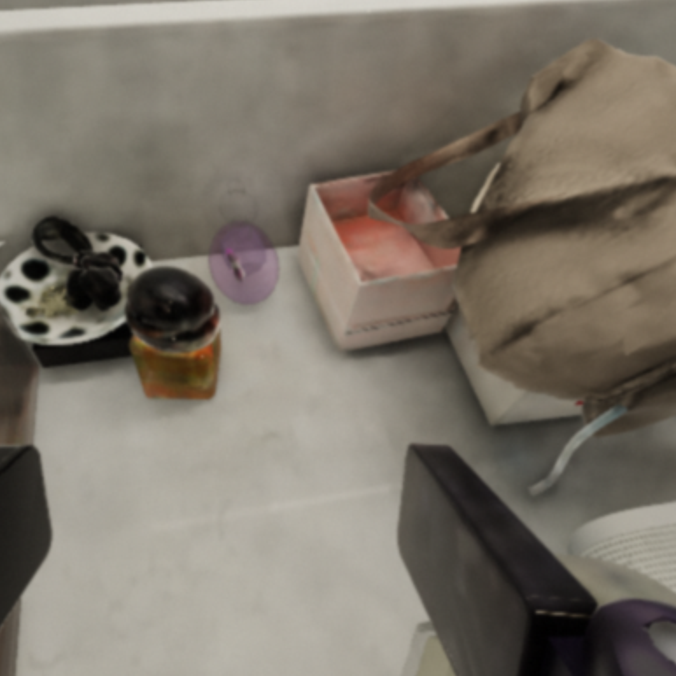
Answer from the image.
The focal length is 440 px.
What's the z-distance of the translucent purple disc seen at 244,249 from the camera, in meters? 0.297 meters
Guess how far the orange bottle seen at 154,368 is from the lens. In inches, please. 9.3 inches
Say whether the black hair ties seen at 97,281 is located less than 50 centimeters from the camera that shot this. yep
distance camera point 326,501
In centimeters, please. 24.2 centimeters
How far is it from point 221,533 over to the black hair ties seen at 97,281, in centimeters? 16.0 centimeters
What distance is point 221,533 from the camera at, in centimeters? 21.9 centimeters
